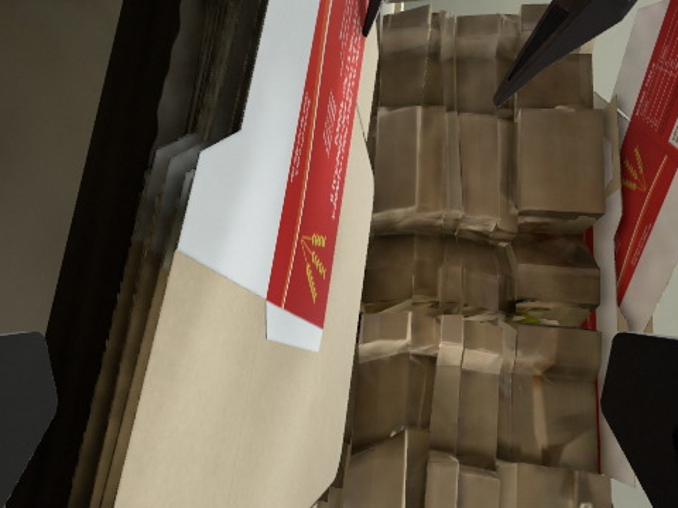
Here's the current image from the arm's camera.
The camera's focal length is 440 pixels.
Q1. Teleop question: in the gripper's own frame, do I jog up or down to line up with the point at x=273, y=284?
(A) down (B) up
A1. A

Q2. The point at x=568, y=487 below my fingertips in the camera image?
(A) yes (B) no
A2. A

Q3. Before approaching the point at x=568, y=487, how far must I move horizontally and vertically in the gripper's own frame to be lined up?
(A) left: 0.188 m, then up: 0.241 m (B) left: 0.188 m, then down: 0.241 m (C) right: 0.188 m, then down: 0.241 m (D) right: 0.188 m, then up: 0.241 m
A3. C

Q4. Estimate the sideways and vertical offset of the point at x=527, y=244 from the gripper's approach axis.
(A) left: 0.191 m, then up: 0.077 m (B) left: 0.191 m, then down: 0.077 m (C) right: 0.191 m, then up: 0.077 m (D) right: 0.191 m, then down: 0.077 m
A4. D

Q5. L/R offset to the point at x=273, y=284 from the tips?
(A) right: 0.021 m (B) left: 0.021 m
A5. B

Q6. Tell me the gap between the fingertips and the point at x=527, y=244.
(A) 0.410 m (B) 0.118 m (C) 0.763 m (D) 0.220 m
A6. A

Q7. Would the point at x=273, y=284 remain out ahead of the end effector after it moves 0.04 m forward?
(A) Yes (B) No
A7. A

